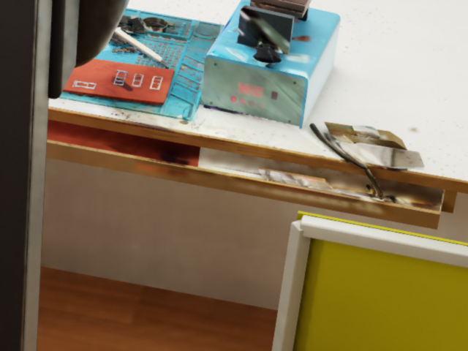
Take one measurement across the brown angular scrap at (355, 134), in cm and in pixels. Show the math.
Physical span ≈ 11.3 cm
Opposite edges: (329, 131), (403, 142)
Apparent span = √((403 − 329)² + (142 − 131)²) = 75 px
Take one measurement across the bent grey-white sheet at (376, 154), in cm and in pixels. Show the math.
Physical span ≈ 11.3 cm
Opposite edges: (346, 150), (422, 162)
Apparent span = √((422 − 346)² + (162 − 150)²) = 77 px
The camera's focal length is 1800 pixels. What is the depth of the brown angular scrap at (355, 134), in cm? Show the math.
Depth = focal length × physical span ÷ apparent span = 1800 × 11.3 ÷ 75 = 271.2 cm
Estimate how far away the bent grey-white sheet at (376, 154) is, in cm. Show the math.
Depth = focal length × physical span ÷ apparent span = 1800 × 11.3 ÷ 77 = 264.2 cm
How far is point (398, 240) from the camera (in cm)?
225.0
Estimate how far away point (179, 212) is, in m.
3.49
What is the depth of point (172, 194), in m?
3.47
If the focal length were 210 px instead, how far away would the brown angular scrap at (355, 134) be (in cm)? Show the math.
Depth = focal length × physical span ÷ apparent span = 210 × 11.3 ÷ 75 = 31.6 cm
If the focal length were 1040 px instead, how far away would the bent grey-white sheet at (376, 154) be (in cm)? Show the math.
Depth = focal length × physical span ÷ apparent span = 1040 × 11.3 ÷ 77 = 152.6 cm
